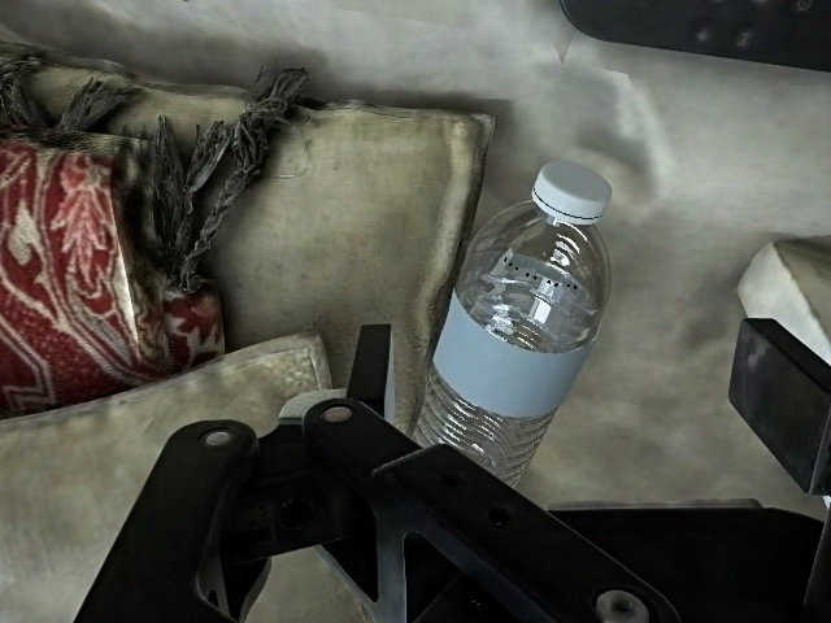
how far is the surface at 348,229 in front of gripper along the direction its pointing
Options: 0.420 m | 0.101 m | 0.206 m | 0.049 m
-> 0.101 m
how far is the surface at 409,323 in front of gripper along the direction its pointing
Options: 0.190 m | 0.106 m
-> 0.106 m
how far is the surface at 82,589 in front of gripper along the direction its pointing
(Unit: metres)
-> 0.023 m
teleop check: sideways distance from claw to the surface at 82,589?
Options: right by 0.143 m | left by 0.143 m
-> left by 0.143 m
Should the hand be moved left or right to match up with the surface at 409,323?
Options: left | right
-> left
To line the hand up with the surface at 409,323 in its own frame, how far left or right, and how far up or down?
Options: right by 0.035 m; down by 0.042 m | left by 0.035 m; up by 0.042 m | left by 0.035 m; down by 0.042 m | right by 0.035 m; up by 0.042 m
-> left by 0.035 m; down by 0.042 m
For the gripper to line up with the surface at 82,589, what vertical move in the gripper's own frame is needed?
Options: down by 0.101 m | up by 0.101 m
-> down by 0.101 m
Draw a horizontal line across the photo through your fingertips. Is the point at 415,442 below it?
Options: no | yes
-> yes
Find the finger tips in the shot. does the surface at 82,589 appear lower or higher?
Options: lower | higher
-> lower
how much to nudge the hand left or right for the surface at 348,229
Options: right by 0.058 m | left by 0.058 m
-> left by 0.058 m
